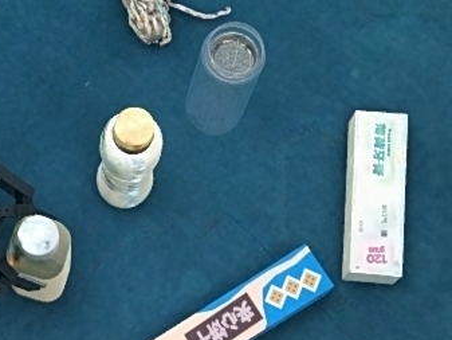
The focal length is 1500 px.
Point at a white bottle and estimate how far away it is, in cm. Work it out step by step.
Position in the image: (125, 175)
Edge pixels: (102, 157), (152, 168)
Size in the image = √((152 - 102)² + (168 - 157)²) = 51 px
Actual size ≈ 5.4 cm
Distance = focal length · actual size / size in the image = 1500 · 5.4 / 51 = 158.8 cm
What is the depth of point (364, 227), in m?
1.646
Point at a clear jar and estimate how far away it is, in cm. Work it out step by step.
Position in the image: (211, 96)
Edge pixels: (195, 65), (253, 91)
Size in the image = √((253 - 195)² + (91 - 65)²) = 64 px
Actual size ≈ 6.7 cm
Distance = focal length · actual size / size in the image = 1500 · 6.7 / 64 = 157.0 cm
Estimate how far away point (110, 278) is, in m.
1.675
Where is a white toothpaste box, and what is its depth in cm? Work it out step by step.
Position in the image: (384, 179)
Edge pixels: (371, 282), (378, 112)
Size in the image = √((378 - 371)² + (282 - 112)²) = 170 px
Actual size ≈ 19.1 cm
Distance = focal length · actual size / size in the image = 1500 · 19.1 / 170 = 168.5 cm
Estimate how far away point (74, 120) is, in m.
1.720
